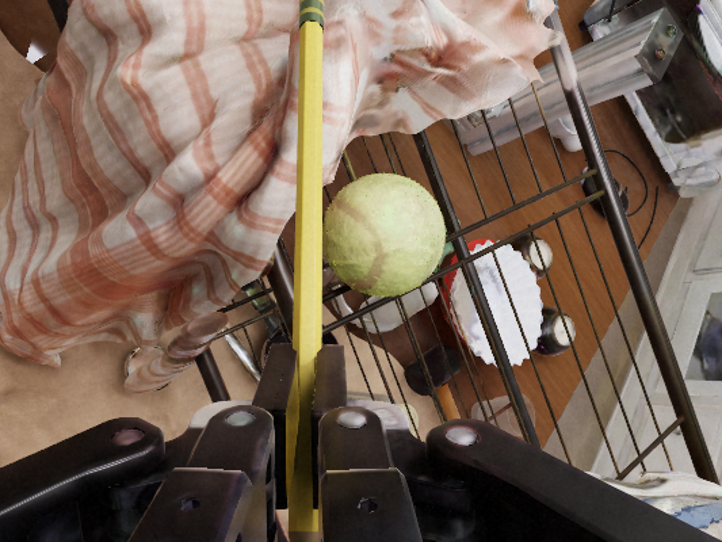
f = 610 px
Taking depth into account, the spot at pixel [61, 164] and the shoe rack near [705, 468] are 0.524 metres apart.
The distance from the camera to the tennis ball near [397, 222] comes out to 0.288 metres.
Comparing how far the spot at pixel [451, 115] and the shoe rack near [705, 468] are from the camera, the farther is the shoe rack near [705, 468].
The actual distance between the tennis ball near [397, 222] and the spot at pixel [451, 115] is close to 0.089 metres.
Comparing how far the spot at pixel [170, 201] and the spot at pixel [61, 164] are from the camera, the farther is the spot at pixel [61, 164].
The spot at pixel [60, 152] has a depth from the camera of 0.366 metres.
